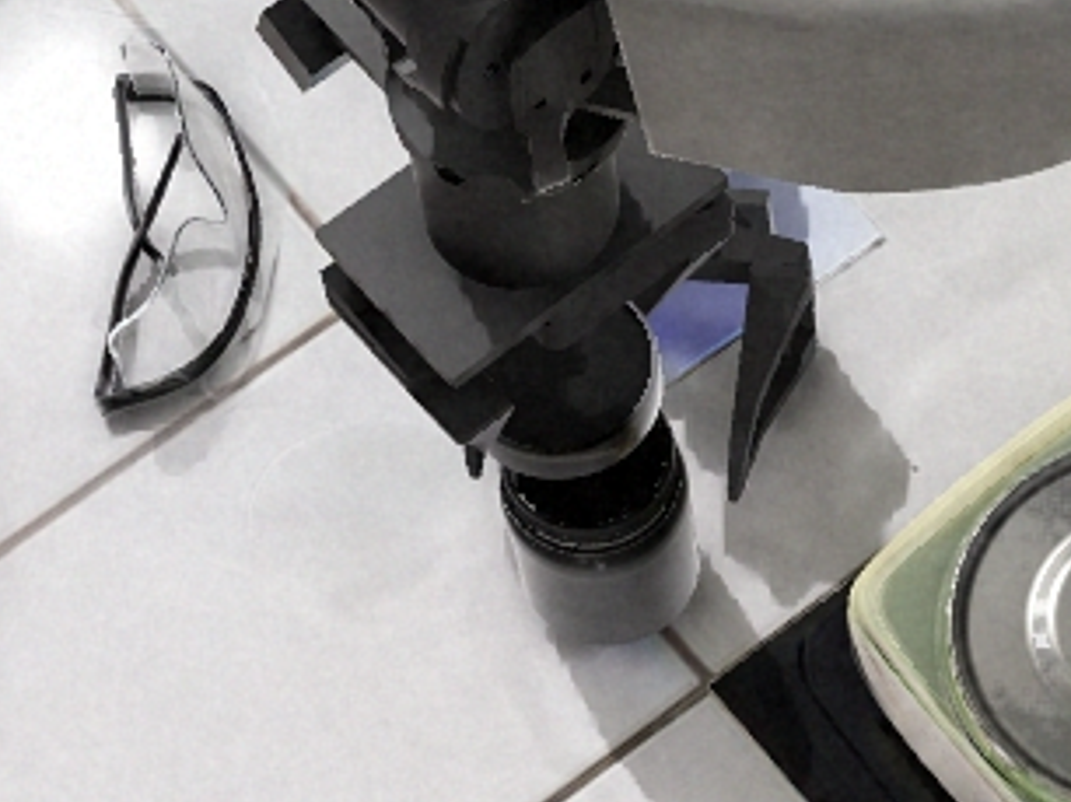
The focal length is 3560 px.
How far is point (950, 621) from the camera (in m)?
1.18
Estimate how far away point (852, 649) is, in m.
1.23
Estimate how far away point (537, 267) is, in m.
1.01
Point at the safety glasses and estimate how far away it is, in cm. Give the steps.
Position in the image: (166, 358)
Opposite edges: (173, 391), (192, 77)
Apparent span = sqrt((192 - 173)^2 + (391 - 77)^2) = 315 px
Real span: about 12.1 cm
Depth = focal length * real span / apparent span = 3560 * 12.1 / 315 = 136.7 cm
